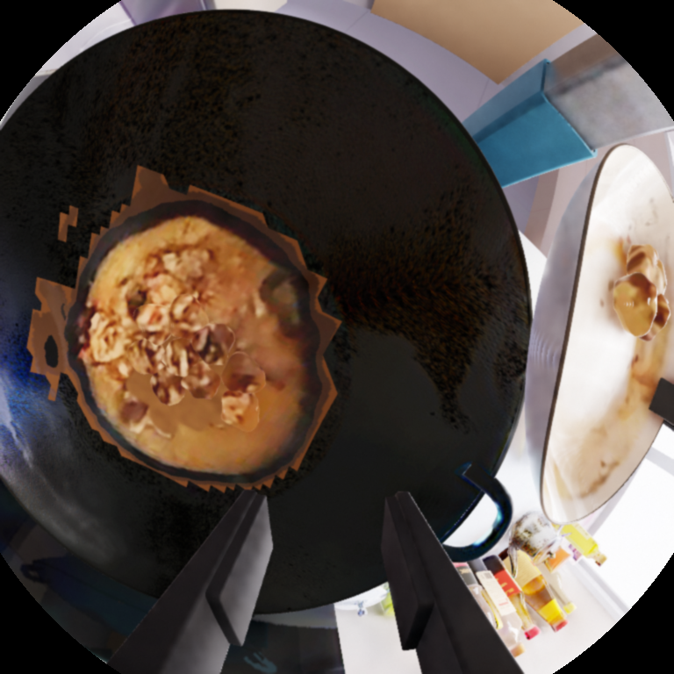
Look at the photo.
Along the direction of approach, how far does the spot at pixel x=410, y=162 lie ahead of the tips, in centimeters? around 3.5 centimeters
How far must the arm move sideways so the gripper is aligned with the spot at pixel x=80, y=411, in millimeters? 217 millimeters to the left
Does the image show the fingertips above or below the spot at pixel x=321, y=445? below
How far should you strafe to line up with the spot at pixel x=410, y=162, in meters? 0.037 meters to the right
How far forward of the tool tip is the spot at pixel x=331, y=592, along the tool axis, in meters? around 0.079 meters
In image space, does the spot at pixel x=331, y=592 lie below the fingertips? yes
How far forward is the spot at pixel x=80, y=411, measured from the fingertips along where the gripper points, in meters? around 0.087 meters
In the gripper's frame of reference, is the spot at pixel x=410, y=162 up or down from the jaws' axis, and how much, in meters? 0.138 meters up
